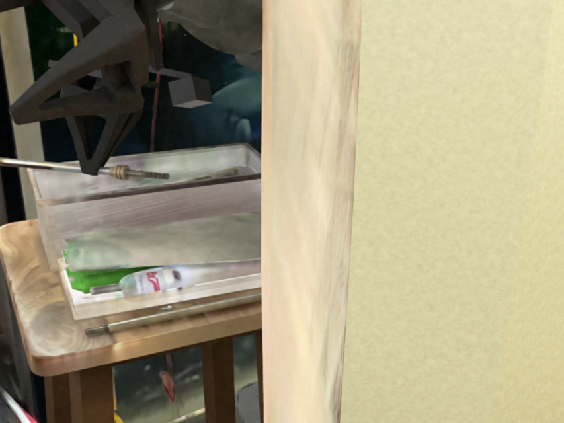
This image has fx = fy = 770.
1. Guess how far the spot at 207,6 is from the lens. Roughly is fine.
0.81 meters
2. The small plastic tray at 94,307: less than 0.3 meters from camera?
no
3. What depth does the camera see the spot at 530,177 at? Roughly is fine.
0.41 meters
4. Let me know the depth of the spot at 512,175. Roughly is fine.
0.41 meters
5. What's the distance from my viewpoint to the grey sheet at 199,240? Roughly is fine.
0.78 meters
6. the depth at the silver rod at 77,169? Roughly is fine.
0.76 meters
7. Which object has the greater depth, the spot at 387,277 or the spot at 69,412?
the spot at 69,412
